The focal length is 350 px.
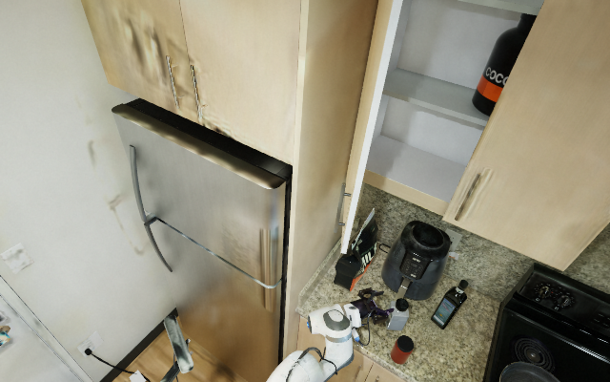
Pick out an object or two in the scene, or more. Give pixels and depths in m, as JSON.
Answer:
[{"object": "whey protein bag", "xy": [348, 263], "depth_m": 1.580}, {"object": "cabinet door", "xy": [391, 18], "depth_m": 0.660}, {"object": "air fryer", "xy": [421, 244], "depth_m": 1.523}, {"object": "fridge", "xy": [172, 179], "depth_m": 1.269}]

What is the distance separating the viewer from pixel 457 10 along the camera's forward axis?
115.2 cm

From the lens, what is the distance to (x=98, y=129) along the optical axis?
56.40 inches

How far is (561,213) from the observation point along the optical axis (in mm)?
1034

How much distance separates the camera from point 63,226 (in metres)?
1.472

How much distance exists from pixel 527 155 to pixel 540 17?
14.40 inches

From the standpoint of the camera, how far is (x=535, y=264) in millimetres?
1475

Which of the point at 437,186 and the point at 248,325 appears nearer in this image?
the point at 437,186

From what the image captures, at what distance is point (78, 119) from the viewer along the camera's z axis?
134.7 cm

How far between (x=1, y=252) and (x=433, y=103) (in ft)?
5.445

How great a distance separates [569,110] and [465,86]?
42.9 cm

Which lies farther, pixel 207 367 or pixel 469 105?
pixel 207 367

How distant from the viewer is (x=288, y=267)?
4.364 feet

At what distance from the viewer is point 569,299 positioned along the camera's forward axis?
55.18 inches

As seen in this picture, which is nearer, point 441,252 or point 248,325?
point 441,252

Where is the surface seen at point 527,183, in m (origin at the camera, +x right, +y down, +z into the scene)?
(0.672, -0.022, 1.041)

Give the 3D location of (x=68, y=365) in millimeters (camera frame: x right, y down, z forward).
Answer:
(-1241, 911, 1808)

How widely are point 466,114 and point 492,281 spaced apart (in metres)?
0.975
